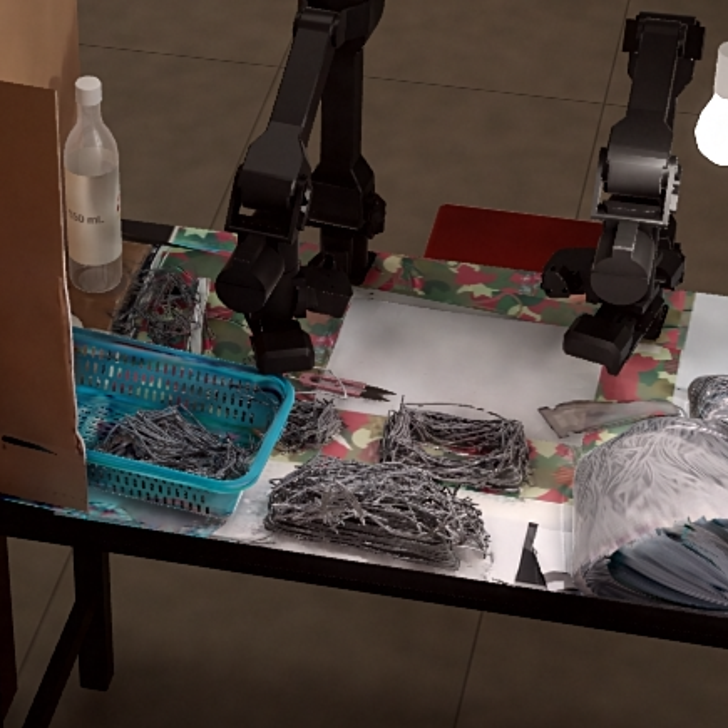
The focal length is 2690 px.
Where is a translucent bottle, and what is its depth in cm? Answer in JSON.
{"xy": [87, 258], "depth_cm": 310.8}
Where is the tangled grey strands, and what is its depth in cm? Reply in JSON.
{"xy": [188, 295], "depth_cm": 313.9}
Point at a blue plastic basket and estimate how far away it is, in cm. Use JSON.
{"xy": [280, 390], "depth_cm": 290.8}
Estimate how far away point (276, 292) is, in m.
2.896
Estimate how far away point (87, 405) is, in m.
2.973
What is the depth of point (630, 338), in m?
2.725
